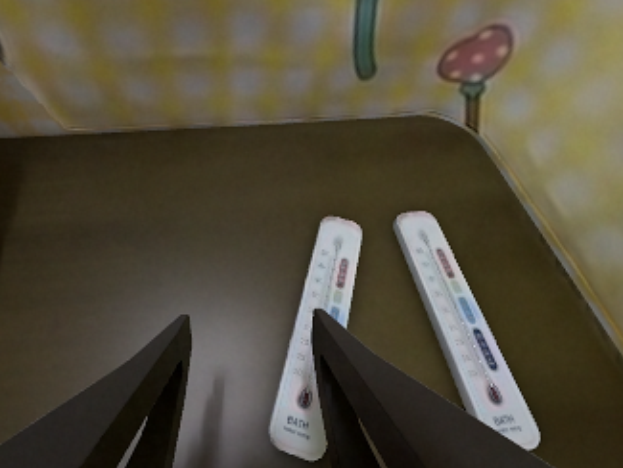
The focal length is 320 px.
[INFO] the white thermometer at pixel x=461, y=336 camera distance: 21.3 centimeters
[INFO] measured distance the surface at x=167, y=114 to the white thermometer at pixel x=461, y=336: 25.9 centimeters
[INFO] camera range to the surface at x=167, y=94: 22.6 centimeters
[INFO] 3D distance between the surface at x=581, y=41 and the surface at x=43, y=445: 31.6 centimeters
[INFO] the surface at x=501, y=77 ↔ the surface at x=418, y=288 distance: 18.8 centimeters
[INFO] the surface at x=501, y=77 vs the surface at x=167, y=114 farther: the surface at x=501, y=77
